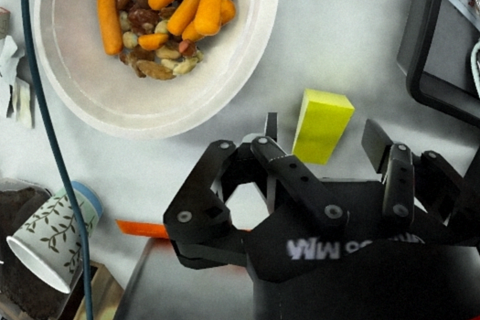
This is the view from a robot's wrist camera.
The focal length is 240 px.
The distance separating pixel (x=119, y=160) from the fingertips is 0.189 metres.
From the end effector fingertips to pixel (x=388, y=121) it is 0.058 metres.
